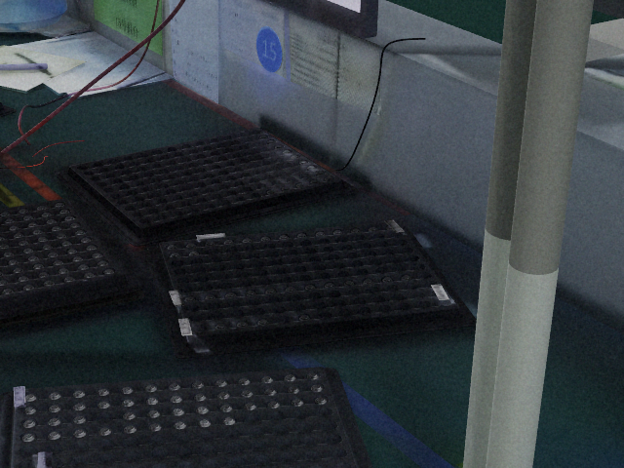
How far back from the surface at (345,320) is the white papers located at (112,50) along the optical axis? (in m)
Around 0.727 m, I think.
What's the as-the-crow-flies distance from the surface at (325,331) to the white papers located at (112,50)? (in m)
They're about 0.876 m apart.
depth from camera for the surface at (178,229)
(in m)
About 1.282 m.
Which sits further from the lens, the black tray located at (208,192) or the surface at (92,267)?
Farther: the black tray located at (208,192)
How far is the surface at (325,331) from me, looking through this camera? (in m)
1.099 m, roughly.
